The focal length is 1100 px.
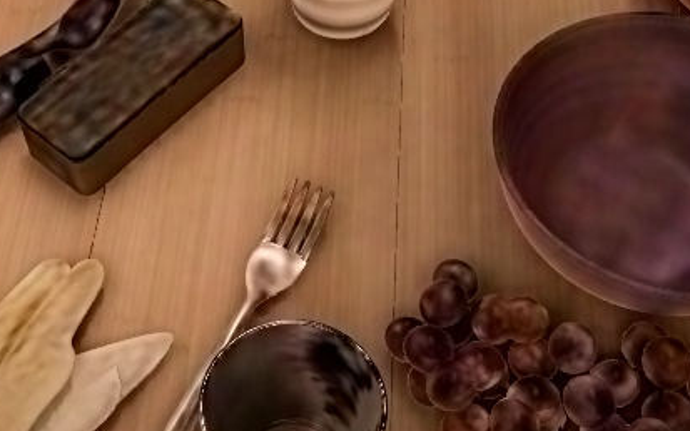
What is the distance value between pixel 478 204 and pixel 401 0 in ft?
0.46

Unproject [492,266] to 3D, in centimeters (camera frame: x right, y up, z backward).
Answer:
(6.9, -2.4, -53.6)

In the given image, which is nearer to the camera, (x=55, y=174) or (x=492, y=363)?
(x=492, y=363)

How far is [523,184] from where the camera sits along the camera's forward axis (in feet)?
1.75

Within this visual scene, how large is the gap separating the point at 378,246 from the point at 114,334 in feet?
0.44

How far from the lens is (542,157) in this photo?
550 mm

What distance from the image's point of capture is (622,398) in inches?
19.13

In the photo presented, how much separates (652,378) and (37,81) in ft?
1.09

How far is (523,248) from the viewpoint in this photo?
54.2cm

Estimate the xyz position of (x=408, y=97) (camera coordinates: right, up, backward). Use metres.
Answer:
(0.034, 0.063, -0.589)

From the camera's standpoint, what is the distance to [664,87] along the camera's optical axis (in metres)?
0.56

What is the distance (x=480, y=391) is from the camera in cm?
48.7

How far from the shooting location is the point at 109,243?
53.5 centimetres

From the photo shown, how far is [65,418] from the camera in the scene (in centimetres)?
47.6

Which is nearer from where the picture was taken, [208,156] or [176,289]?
[176,289]

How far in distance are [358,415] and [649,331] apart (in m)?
0.14
